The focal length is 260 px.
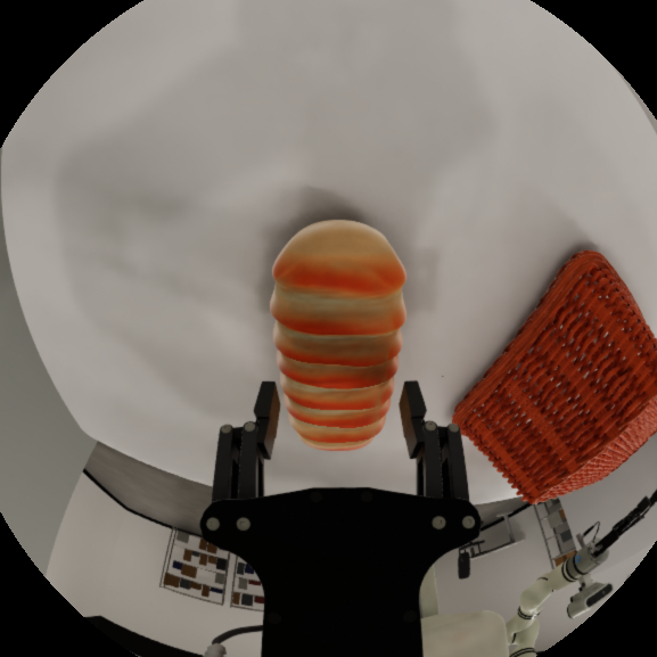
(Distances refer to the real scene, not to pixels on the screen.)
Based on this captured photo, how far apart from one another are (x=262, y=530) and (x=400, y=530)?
41mm

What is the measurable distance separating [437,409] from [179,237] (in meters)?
0.222

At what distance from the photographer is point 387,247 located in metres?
0.097

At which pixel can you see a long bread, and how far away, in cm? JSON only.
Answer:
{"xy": [338, 310], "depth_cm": 9.9}

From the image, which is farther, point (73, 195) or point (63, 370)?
point (63, 370)

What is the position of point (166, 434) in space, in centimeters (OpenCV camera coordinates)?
(-18.2, 11.7, 24.0)

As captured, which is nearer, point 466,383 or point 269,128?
point 269,128

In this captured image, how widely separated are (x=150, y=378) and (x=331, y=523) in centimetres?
19.8

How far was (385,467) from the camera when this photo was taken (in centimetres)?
25.9

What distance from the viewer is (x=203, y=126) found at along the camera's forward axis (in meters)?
0.091

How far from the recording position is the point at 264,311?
0.491 ft

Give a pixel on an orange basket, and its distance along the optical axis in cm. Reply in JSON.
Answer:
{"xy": [600, 437], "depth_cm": 8.4}

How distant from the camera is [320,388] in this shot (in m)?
0.124

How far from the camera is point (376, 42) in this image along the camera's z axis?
0.219ft

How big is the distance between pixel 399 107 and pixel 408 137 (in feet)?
0.050

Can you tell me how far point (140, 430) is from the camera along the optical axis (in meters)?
0.245

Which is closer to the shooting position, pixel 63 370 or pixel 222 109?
pixel 222 109

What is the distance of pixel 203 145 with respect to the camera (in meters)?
0.096

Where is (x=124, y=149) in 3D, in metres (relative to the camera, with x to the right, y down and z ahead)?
(-0.114, -0.098, 0.091)
